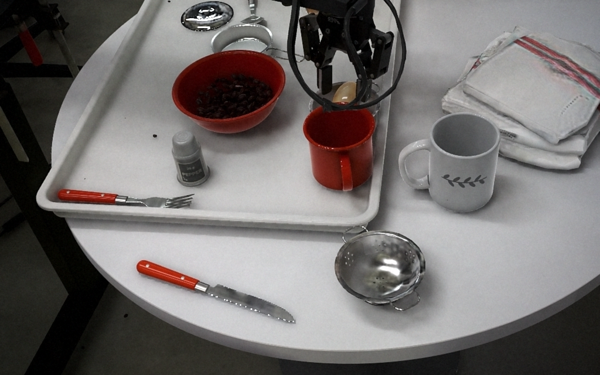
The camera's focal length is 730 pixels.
### From the camera, how far is the knife at (239, 296)? Give it in inches. Return JSON.
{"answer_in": 33.3}

### Depth-wise, the grey shaker at (186, 164) or the spot at pixel (377, 14): which comes first? Return JSON.
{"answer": "grey shaker at (186, 164)"}

### Need depth of the white mug at (459, 164) from the camera. Give it in inches. Return JSON.
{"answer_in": 33.4}

### How far away does the steel colander at (367, 258) sit from the point where this was shot? Give it in inches. Return JSON.
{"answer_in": 33.6}

### Is the towel at (524, 74) less than 90 inches out from the lens? Return JSON.
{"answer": true}

### Where along the depth axis is the spot at pixel (218, 153), counting from the camera? Give it in inches. Return JSON.
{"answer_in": 40.3}

### How far does the camera sit from the spot at pixel (98, 83)? Give it in inches. Return JSON.
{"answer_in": 46.3}

